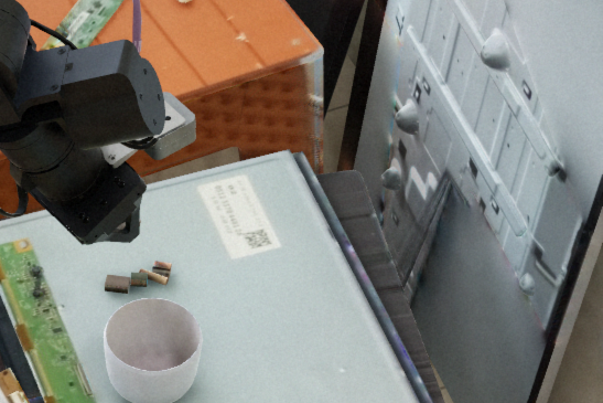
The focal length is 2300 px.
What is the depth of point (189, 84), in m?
2.146
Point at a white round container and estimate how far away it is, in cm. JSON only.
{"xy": [152, 329], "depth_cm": 190.6}
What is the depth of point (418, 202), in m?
2.328
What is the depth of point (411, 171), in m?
2.328
